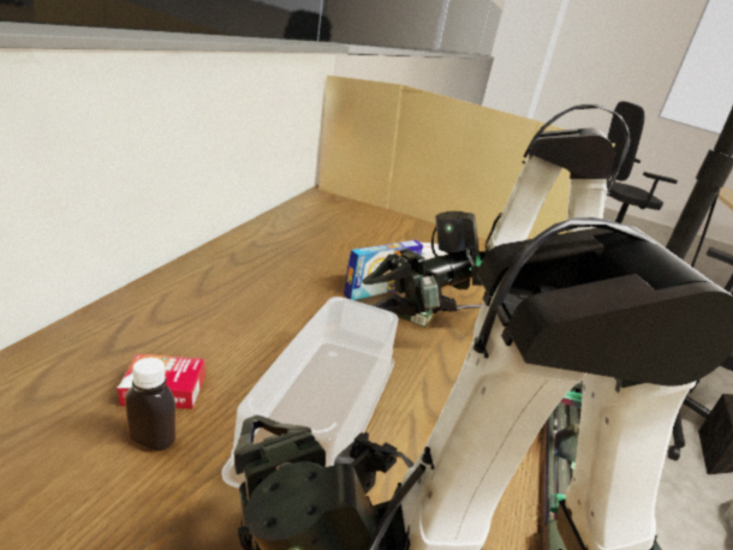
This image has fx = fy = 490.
- What's the depth to the dark bottle at pixel (153, 404)? Give it in centimetres. Leave out the unit.
= 58.1
- Determine whether the spot at (81, 348) is located at a distance greater than 39 centimetres from the camera. True or false?
= True
- Tell me how far it is between the dark bottle at pixel (153, 404) and the spot at (286, 209). Give it in centimetres. Leave out the unit.
= 83.2
- depth from camera for the spot at (301, 500)
Give it in centimetres. Leave out the unit.
= 32.0
- Find the real distance, not the image one, between the spot at (310, 216) and the spot at (81, 348). Give it in centimetres. Leave out the unit.
= 67.8
